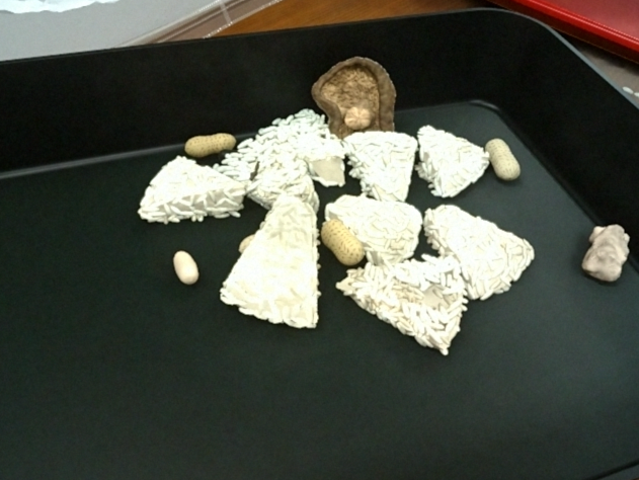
the peanut shell at (224,141) observed depth	0.234 metres
line length the peanut shell at (224,141) to the food crumb at (612,241)	0.147 metres
the food crumb at (612,241) camera depth	0.205 metres
depth order the surface at (613,223) vs the surface at (563,393) - farther	the surface at (613,223)
